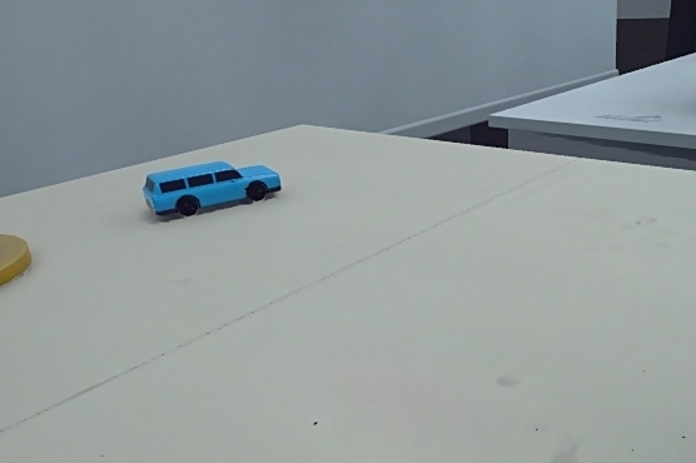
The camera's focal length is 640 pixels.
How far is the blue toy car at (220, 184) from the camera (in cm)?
49.3
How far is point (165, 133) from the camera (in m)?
0.85
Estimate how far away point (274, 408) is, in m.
0.26
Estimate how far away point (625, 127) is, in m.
0.85
